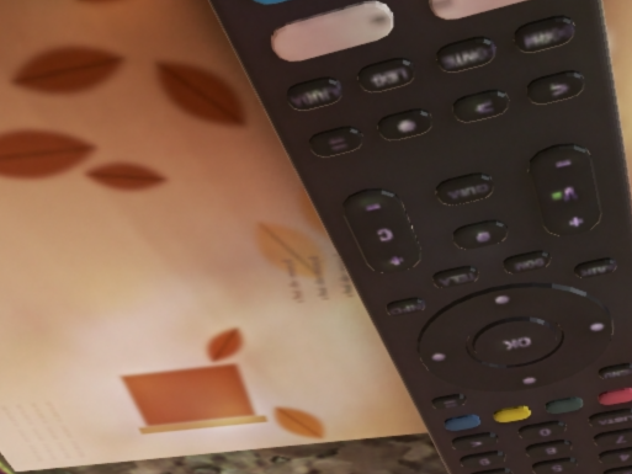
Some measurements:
Q1. From the camera, how far is the point at 5,54?
A1. 0.169 m

Q2. ok so the point at 403,237 and the point at 506,76, which one is further away from the camera in this shot
A2. the point at 403,237

Q3. I want to know how far the point at 524,287 is from the camera.
A3. 0.191 m

Q4. How far from the camera would you say the point at 349,299 is?
A4. 0.218 m

Q5. How far is it from the point at 349,299 over to the point at 19,361?
A5. 0.073 m

Q6. Estimate the real-world distance between the point at 506,76 and the point at 628,415.
A6. 0.102 m

